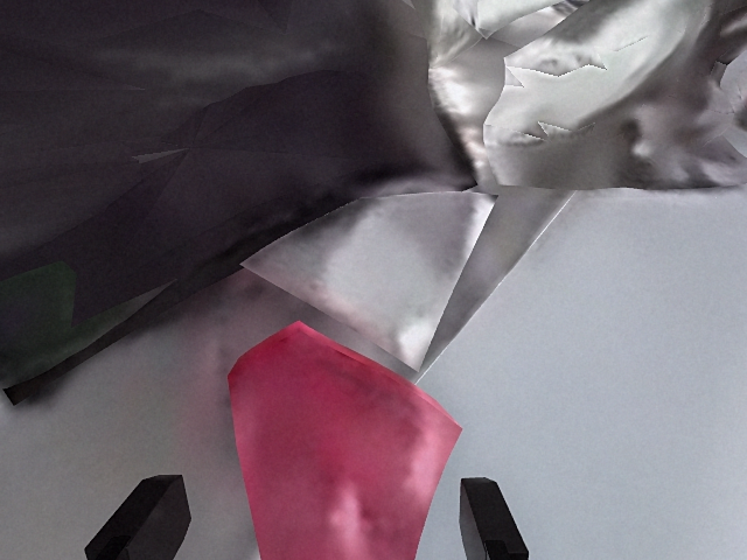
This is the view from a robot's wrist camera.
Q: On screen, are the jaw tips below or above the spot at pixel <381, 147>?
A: Below.
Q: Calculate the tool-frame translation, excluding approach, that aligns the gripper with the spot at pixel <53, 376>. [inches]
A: Left 4.1in and up 0.5in.
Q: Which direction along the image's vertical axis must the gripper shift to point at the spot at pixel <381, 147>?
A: Up.
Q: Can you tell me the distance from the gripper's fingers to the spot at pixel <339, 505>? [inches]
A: 0.4in.
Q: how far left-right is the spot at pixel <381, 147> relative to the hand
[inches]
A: Right 0.7in.
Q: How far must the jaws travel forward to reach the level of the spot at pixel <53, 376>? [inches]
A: 1.5in.
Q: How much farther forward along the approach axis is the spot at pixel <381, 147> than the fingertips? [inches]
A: 4.4in.
